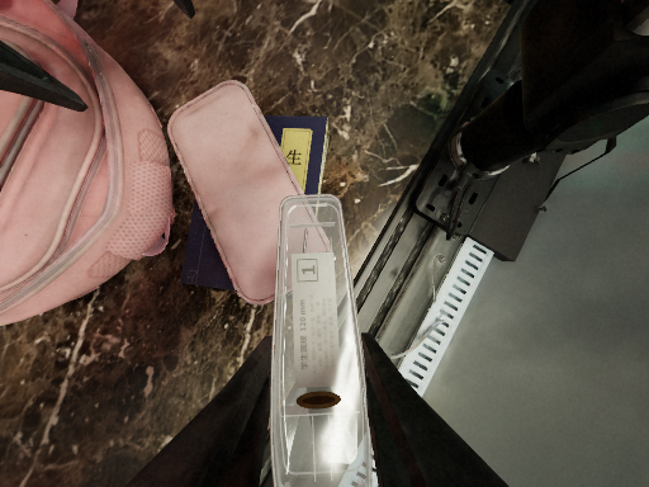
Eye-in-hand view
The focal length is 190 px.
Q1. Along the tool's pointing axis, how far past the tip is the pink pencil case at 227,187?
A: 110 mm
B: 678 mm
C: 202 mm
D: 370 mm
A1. A

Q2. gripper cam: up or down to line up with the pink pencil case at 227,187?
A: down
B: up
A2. B

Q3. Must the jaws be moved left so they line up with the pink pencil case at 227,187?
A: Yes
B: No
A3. A

